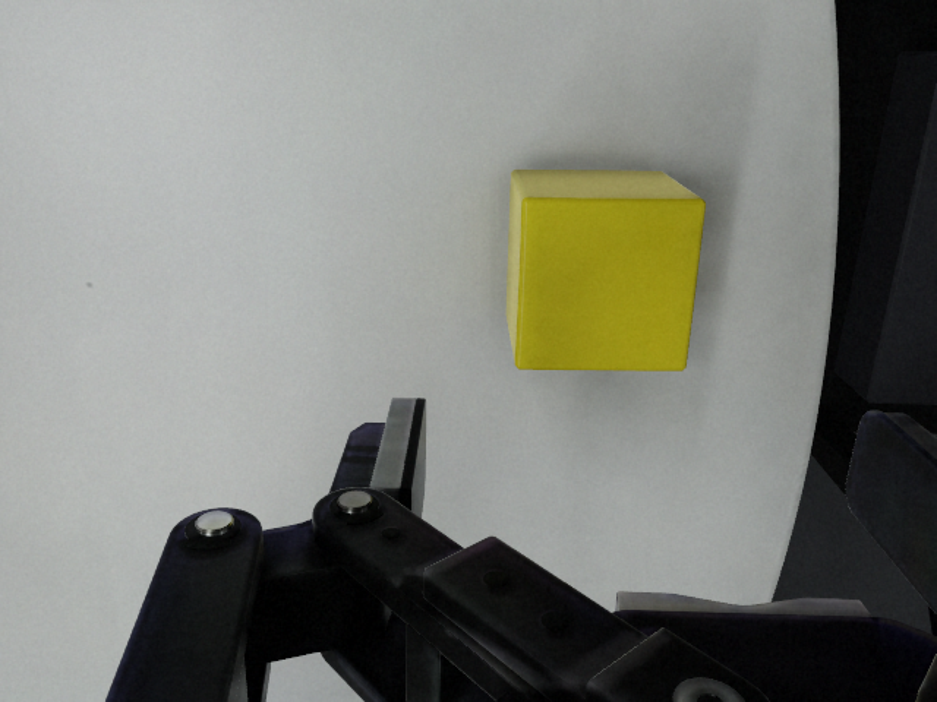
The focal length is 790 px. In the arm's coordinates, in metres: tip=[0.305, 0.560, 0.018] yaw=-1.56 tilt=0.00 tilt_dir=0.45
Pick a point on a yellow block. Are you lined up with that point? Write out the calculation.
Yellow block: at (577, 291)
Going straight down, the gripper lands at: (591, 332)
Offset right in the picture ≈ -0.005 m
Offset up in the picture ≈ 0.012 m
Picture right, in the arm's axes = (cos(yaw), sin(yaw)) = (cos(-1.56), sin(-1.56)) = (0.011, -1.000)
Picture up, in the arm's axes = (-sin(yaw), cos(yaw)) = (1.000, 0.011)
Move = offset right × picture right + offset up × picture up = -0.005 × (0.011, -1.000) + 0.012 × (1.000, 0.011) = (0.012, 0.005) m
Goal = tip + move = (0.305, 0.560) + (0.012, 0.005) = (0.317, 0.565) m
Distance to move = √(0.012² + 0.005²) = 0.013 m
Lined up (within 0.02 m)? 0.013 < 0.02, so yes
